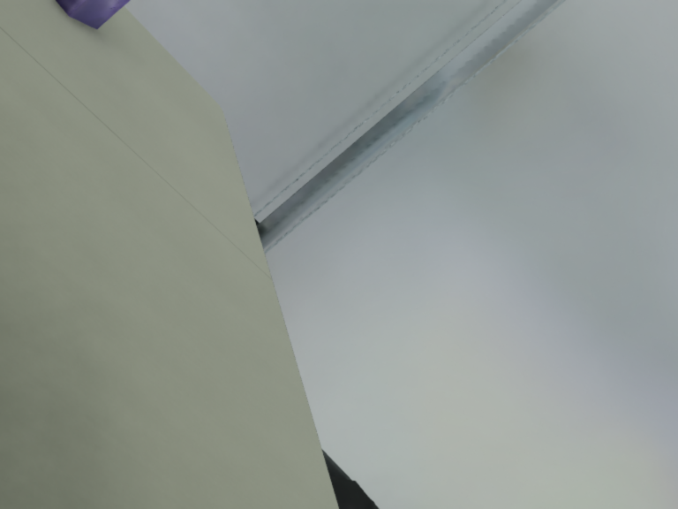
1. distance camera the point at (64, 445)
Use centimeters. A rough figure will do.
~27 cm
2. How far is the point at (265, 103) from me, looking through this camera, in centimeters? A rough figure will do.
~121 cm
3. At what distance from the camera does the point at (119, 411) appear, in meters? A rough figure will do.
~0.31 m
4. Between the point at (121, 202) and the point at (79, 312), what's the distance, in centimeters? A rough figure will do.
~14 cm
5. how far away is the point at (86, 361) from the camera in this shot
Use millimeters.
~312 mm
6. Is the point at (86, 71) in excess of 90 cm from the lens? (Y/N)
N
